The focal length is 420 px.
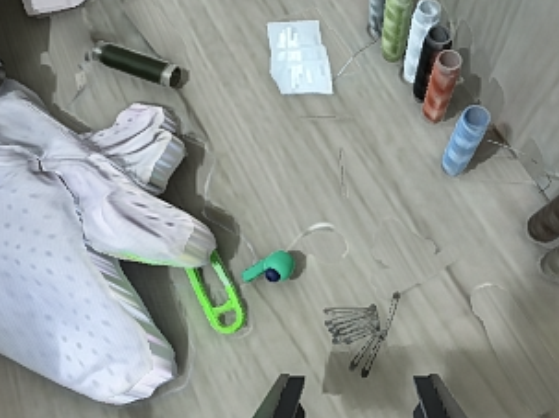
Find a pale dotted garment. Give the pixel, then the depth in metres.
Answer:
[59,236], 0.238 metres

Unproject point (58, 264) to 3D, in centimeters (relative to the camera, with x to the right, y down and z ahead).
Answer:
(-10.9, 2.9, 23.4)

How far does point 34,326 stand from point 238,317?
0.342 ft

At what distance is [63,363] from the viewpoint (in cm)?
24.4

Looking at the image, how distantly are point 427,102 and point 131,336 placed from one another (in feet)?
0.716

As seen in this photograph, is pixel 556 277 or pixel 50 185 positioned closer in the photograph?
pixel 556 277

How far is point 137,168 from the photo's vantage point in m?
0.263

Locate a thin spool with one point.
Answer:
(556, 267)

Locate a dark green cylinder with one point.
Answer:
(161, 70)

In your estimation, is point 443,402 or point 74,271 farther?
point 74,271

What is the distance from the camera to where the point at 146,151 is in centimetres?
27.0

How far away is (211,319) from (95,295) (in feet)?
0.194

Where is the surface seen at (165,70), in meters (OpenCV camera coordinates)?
(-0.074, -0.093, 0.309)

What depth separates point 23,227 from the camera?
0.241 meters

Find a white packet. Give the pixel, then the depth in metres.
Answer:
(294, 41), 0.315 metres

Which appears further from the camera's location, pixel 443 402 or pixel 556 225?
pixel 556 225

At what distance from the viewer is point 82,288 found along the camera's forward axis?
0.233 meters

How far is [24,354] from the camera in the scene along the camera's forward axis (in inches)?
9.76

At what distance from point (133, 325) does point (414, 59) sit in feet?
0.753

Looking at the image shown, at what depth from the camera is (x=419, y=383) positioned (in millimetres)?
175

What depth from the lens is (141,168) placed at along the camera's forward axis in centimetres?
26.2
